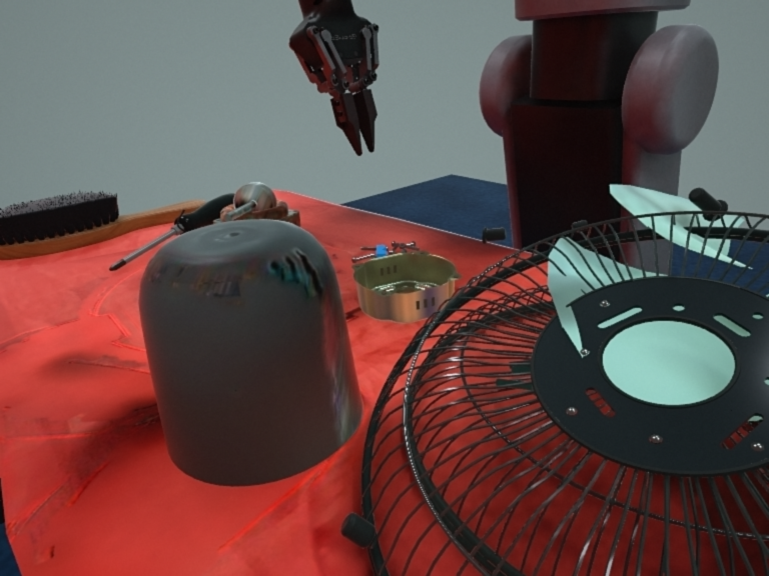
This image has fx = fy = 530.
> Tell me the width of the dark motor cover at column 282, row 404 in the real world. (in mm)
roughly 98 millimeters
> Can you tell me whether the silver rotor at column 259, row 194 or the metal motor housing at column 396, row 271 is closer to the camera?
the metal motor housing
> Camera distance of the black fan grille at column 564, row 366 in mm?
roughly 214 millimeters
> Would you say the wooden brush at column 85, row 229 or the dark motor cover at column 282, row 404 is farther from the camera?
the wooden brush
